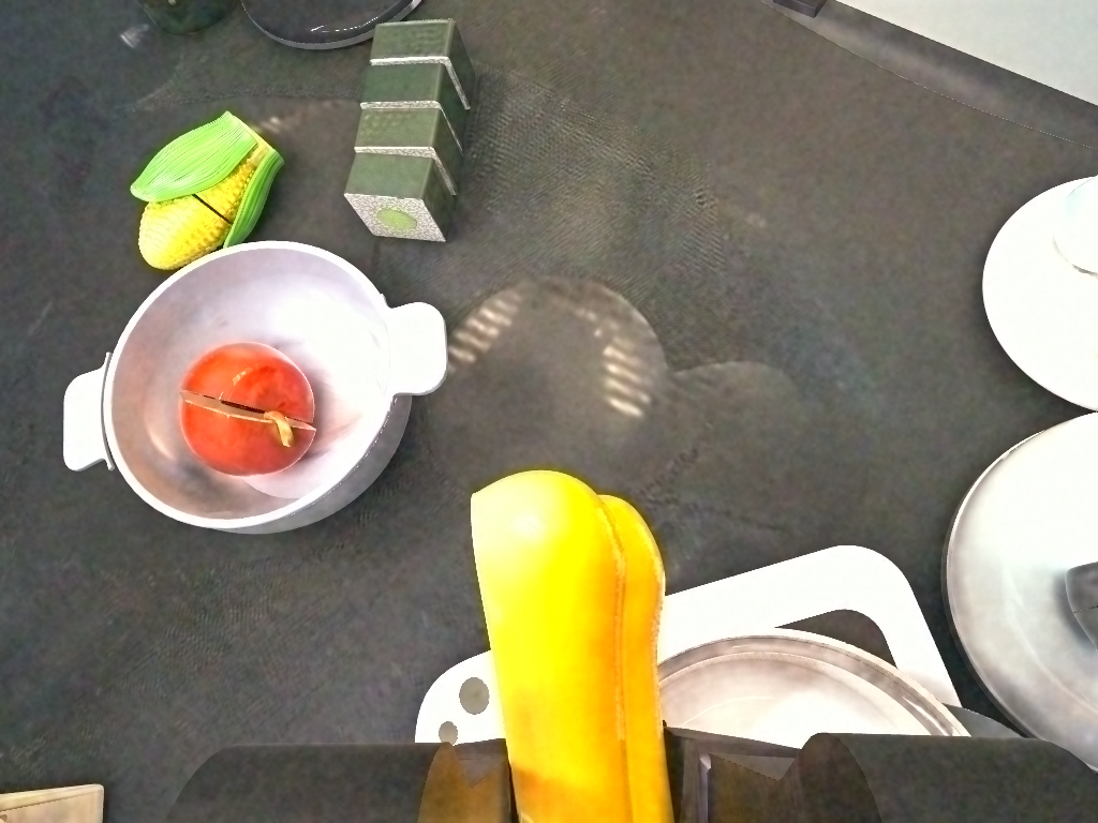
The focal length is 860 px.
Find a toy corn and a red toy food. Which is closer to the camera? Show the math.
Toy corn: at (214, 144), depth ≈ 37.9 cm
Red toy food: at (218, 421), depth ≈ 32.2 cm
Depths: 32.2 < 37.9
Closer to the camera: red toy food
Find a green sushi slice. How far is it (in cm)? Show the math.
Pixel: (426, 92)
Opposite edges: (365, 70), (466, 113)
Size in the image = √((466 − 365)² + (113 − 70)²) = 110 px
Physical size ≈ 5.0 cm
Depth = focal length × physical size ÷ size in the image = 860 × 5.0 ÷ 110 = 39.1 cm
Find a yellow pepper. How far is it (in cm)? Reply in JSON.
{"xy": [594, 638], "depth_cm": 11.5}
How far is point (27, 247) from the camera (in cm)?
43.4
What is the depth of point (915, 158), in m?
0.367
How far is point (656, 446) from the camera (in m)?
0.347
